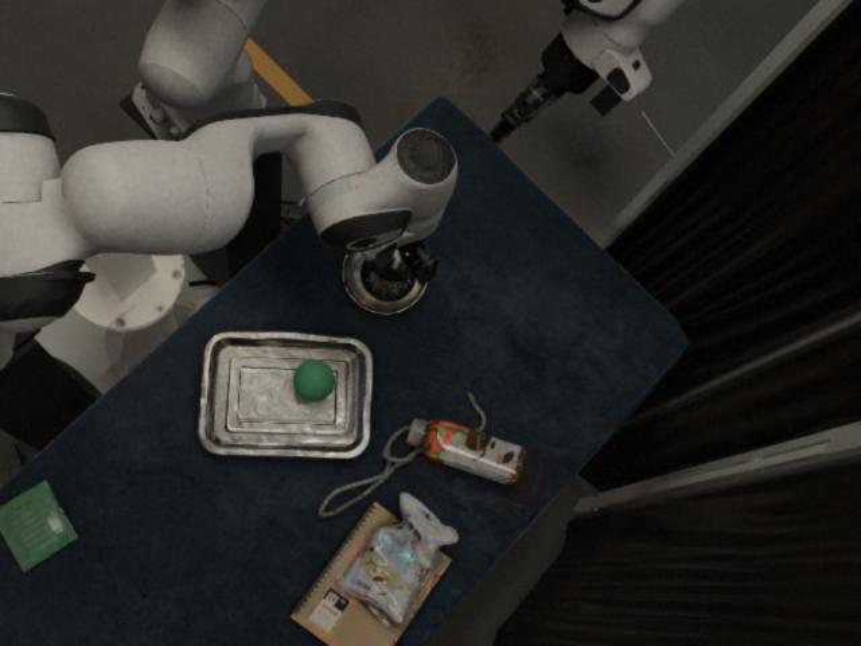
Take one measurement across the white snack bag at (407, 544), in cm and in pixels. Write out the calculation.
Physical span ≈ 15.9 cm
Edges: (368, 602), (430, 510)
Span in the image = √((430 − 368)² + (602 − 510)²) = 111 px
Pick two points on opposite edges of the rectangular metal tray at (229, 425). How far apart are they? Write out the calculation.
Physical span ≈ 25.7 cm
Edges: (200, 392), (372, 397)
Span in the image = √((372 − 200)² + (397 − 392)²) = 172 px
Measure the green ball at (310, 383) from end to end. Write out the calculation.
Physical span ≈ 6.2 cm
Edges: (299, 395), (328, 366)
Span in the image = √((328 − 299)² + (395 − 366)²) = 41 px
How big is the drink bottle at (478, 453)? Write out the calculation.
Physical span ≈ 15.7 cm
Edges: (422, 435), (521, 468)
Span in the image = √((521 − 422)² + (468 − 435)²) = 104 px
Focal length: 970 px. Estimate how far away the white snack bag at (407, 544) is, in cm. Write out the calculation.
Distance = focal length × physical span ÷ span in the image = 970 × 15.9 ÷ 111 = 138.9 cm
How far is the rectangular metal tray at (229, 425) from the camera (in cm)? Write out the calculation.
Distance = focal length × physical span ÷ span in the image = 970 × 25.7 ÷ 172 = 144.9 cm
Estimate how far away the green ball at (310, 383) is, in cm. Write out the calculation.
Distance = focal length × physical span ÷ span in the image = 970 × 6.2 ÷ 41 = 146.7 cm
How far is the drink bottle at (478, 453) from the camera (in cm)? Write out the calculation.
Distance = focal length × physical span ÷ span in the image = 970 × 15.7 ÷ 104 = 146.4 cm
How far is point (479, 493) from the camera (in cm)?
149.6
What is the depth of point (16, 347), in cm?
143.7
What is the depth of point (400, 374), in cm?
152.5
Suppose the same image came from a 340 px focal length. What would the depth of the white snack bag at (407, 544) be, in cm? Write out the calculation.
Distance = focal length × physical span ÷ span in the image = 340 × 15.9 ÷ 111 = 48.7 cm
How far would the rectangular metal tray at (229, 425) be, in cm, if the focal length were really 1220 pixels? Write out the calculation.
Distance = focal length × physical span ÷ span in the image = 1220 × 25.7 ÷ 172 = 182.3 cm
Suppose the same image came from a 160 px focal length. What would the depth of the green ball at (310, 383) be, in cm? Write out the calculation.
Distance = focal length × physical span ÷ span in the image = 160 × 6.2 ÷ 41 = 24.2 cm
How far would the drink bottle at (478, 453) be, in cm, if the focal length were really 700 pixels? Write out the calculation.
Distance = focal length × physical span ÷ span in the image = 700 × 15.7 ÷ 104 = 105.7 cm
